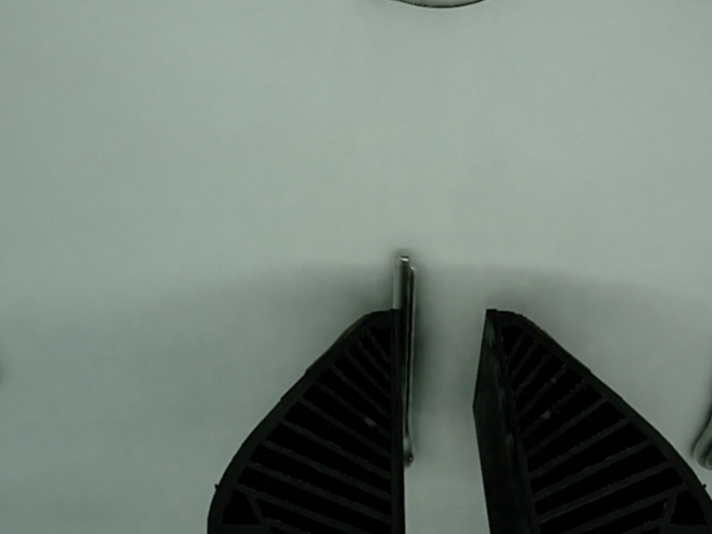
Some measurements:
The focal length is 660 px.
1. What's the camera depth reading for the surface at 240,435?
Approx. 15 cm.
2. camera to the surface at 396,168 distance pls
Approx. 12 cm.
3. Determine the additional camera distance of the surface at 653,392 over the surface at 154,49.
Approx. 3 cm.
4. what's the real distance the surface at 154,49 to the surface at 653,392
Approx. 12 cm.
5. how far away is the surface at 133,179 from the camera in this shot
Approx. 13 cm.
